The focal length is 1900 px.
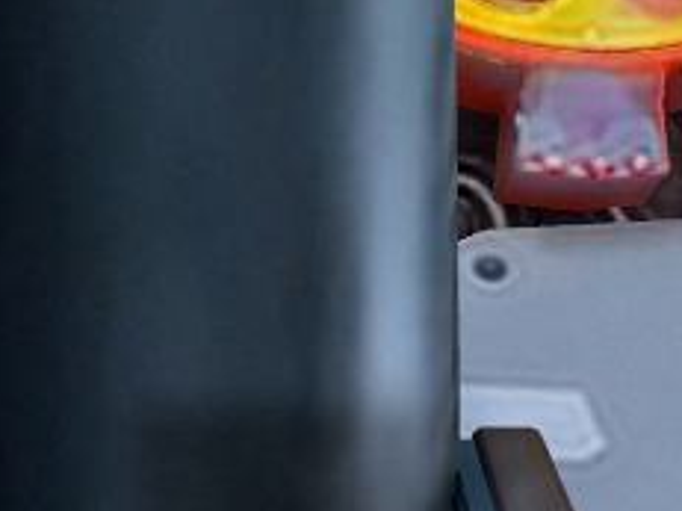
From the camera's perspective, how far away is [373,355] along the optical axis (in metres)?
0.154

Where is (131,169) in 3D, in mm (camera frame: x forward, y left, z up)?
(147, 16, 7)

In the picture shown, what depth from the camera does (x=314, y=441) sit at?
0.153 m

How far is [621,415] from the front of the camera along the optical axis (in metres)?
0.303

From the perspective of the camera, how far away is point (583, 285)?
0.320 metres

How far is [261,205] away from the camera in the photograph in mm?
149

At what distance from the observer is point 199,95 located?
0.481ft

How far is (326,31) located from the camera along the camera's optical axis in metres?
0.147

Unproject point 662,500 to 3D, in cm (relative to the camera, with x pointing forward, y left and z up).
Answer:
(29.2, -4.8, -3.6)

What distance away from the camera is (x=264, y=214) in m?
0.149

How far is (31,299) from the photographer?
0.149 meters

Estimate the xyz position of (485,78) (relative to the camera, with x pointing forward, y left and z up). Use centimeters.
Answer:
(35.1, -2.7, 3.3)
